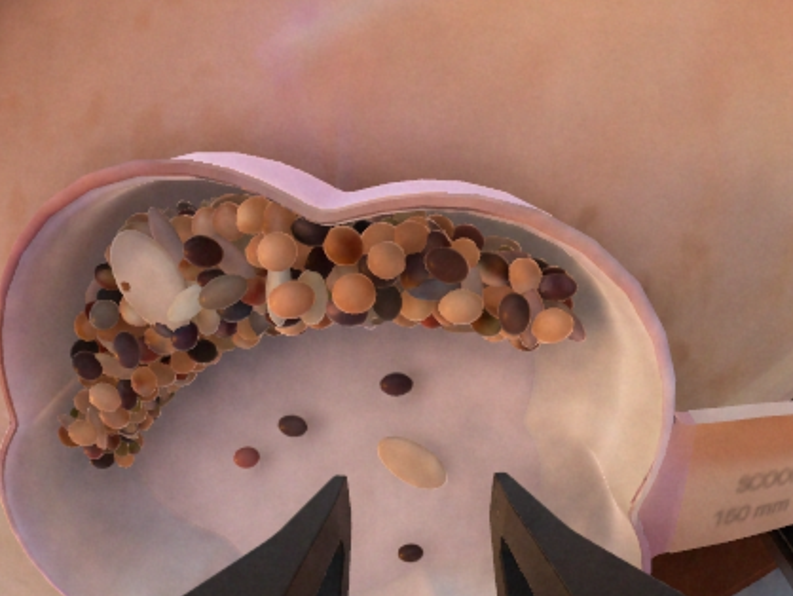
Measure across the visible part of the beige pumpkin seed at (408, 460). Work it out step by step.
Actual span ≈ 2.0 cm
Edges: (377, 445), (447, 480)
Span in the image = √((447 − 377)² + (480 − 445)²) = 78 px
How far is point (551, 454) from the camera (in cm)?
12.5
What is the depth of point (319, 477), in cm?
12.7
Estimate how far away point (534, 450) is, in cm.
12.5
